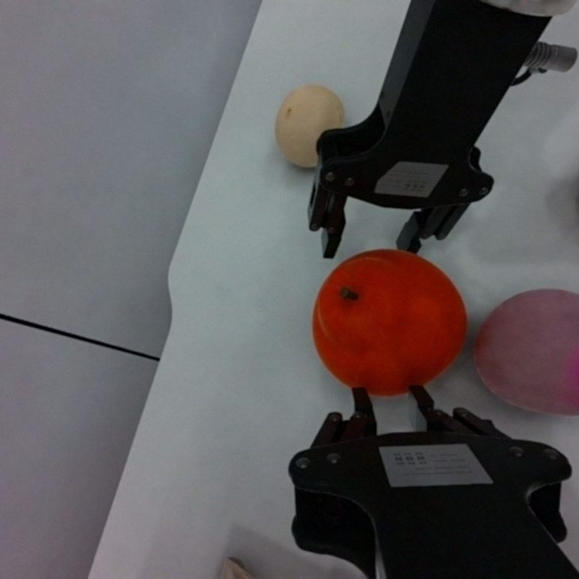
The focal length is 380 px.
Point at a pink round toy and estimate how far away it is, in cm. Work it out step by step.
Location: (543, 361)
Opposite edges: (541, 413), (566, 290)
Apparent size = √((566 - 541)² + (413 - 290)²) = 126 px
Actual size ≈ 5.9 cm
Distance from the camera = focal length × actual size / apparent size = 380 × 5.9 / 126 = 17.8 cm
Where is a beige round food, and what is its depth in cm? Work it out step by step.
Location: (310, 105)
Opposite edges: (283, 155), (330, 89)
Apparent size = √((330 - 283)² + (155 - 89)²) = 81 px
Actual size ≈ 6.1 cm
Distance from the camera = focal length × actual size / apparent size = 380 × 6.1 / 81 = 28.6 cm
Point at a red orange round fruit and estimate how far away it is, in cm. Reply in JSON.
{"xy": [394, 307], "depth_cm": 18.0}
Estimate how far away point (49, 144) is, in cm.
24.1
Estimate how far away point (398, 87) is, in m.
0.151
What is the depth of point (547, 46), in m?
0.147
